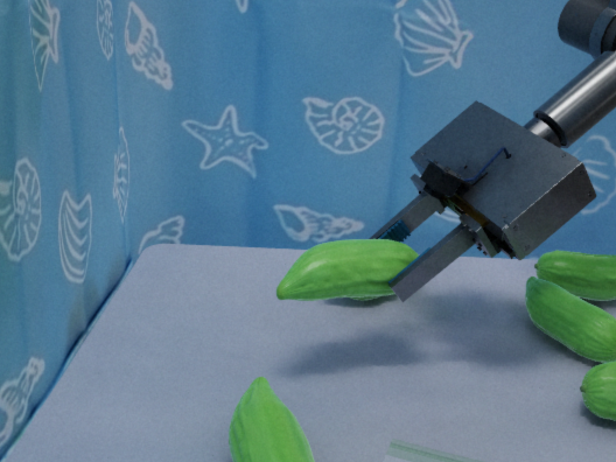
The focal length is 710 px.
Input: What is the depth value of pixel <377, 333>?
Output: The camera is 70.6 cm from pixel <377, 333>.
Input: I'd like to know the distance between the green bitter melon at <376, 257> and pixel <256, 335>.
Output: Roughly 16.5 cm.
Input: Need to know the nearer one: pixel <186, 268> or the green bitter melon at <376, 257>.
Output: The green bitter melon at <376, 257> is in front.
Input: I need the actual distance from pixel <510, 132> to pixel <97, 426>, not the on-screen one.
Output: Close to 41.6 cm.
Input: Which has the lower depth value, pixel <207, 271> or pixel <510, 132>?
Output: Pixel <510, 132>, it seems.
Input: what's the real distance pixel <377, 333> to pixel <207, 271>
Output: About 23.2 cm, straight-line.
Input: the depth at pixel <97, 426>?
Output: 55.0 cm, roughly.
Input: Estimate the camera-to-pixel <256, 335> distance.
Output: Estimated at 69.3 cm.
